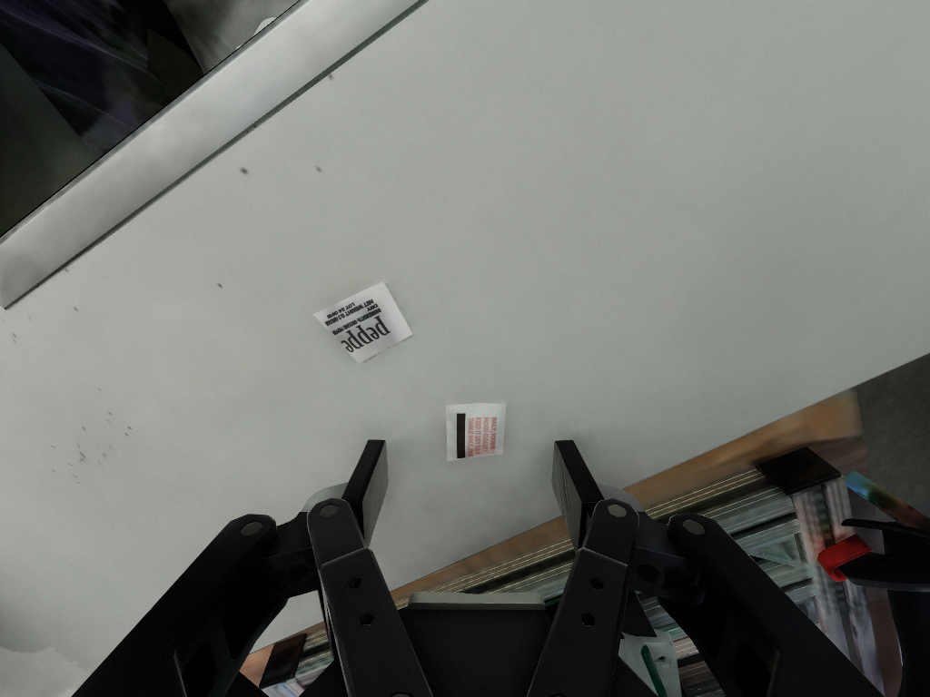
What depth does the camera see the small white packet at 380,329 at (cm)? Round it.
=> 15 cm
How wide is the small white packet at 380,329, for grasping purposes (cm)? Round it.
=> 3 cm
